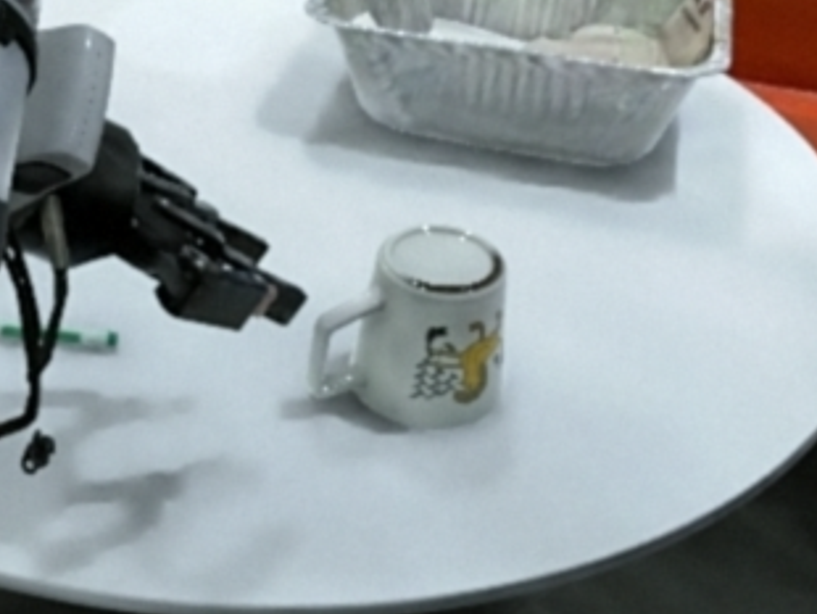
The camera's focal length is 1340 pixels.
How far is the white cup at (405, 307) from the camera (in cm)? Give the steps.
Real span ~ 11.4 cm
Edges: (405, 227), (405, 423)
Apparent span = 423 - 227 = 196 px
Distance from the camera = focal length * real span / apparent span = 1340 * 11.4 / 196 = 77.9 cm
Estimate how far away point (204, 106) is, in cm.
110.1
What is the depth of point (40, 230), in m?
0.602
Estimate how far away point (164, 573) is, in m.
0.670
